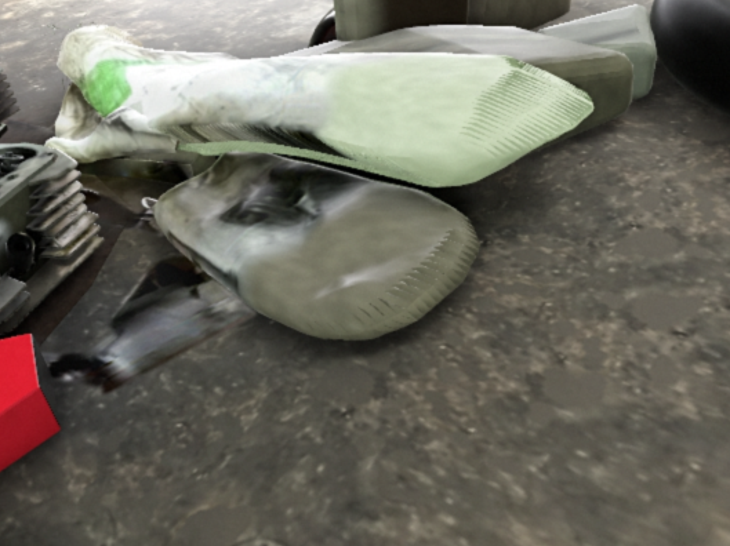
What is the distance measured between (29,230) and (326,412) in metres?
0.28

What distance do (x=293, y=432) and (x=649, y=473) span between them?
191mm

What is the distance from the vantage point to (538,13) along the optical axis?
0.85m

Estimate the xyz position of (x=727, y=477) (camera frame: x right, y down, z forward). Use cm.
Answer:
(18.0, 10.2, 38.1)

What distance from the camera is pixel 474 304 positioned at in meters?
0.49

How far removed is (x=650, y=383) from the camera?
430 mm

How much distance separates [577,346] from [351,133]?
0.711 feet

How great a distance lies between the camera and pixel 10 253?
49.6 centimetres

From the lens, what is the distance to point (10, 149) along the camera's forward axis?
1.814ft

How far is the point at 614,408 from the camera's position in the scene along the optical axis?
0.42m

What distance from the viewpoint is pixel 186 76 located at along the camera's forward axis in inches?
25.12

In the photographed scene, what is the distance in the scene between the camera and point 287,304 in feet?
1.55

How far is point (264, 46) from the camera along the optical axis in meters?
0.90

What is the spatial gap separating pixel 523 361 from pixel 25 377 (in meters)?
0.30

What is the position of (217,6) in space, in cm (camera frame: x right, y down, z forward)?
(-23.1, -41.2, 105.1)

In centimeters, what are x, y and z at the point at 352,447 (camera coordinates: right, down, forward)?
(-1.0, 9.8, 40.8)

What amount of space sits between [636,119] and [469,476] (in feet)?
1.38
